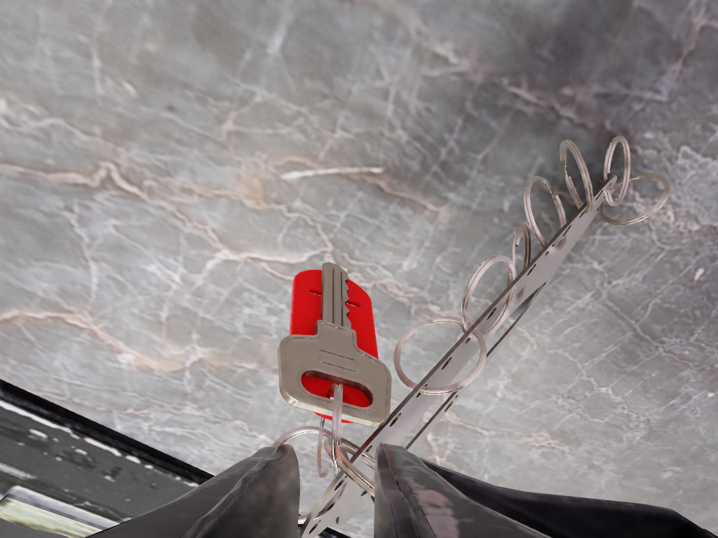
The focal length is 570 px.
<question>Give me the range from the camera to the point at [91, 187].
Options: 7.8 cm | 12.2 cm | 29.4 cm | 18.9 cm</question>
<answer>18.9 cm</answer>
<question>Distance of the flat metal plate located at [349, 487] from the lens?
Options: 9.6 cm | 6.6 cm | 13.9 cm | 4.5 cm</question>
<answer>13.9 cm</answer>
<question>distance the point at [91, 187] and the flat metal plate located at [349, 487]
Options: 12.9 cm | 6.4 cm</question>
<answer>12.9 cm</answer>
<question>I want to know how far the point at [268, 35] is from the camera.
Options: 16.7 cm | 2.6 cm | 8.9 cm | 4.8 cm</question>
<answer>16.7 cm</answer>
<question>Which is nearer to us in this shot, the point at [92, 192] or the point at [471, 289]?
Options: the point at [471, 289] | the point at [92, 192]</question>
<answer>the point at [471, 289]</answer>
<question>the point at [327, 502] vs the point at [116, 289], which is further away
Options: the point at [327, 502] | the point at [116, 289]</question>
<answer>the point at [116, 289]</answer>
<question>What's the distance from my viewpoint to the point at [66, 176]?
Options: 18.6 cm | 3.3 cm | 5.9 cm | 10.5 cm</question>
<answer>18.6 cm</answer>
